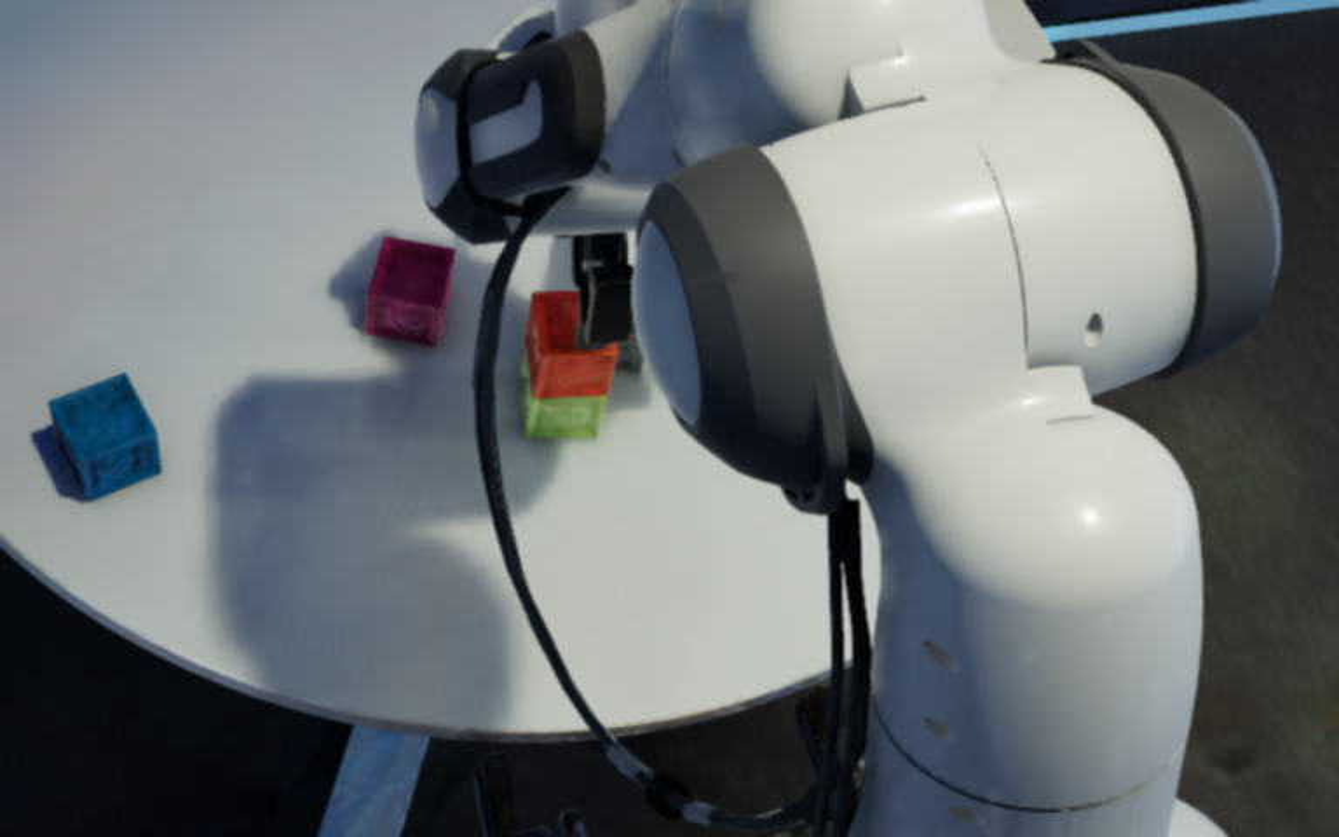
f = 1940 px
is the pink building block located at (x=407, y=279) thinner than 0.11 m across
Yes
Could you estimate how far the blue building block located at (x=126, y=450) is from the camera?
1.29 m
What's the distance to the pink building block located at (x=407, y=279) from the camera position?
1.39 m
